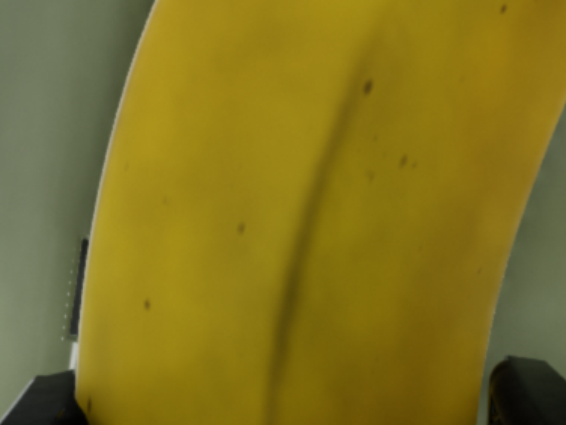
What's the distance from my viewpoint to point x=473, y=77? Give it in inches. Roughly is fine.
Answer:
Approx. 4 inches
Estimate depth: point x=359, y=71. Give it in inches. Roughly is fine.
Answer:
Approx. 3 inches
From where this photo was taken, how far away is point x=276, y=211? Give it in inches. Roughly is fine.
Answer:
Approx. 3 inches
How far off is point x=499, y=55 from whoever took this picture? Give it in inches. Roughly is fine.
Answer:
Approx. 4 inches
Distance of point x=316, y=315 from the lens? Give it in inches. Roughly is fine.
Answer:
Approx. 4 inches
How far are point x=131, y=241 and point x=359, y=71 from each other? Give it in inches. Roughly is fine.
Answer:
Approx. 1 inch
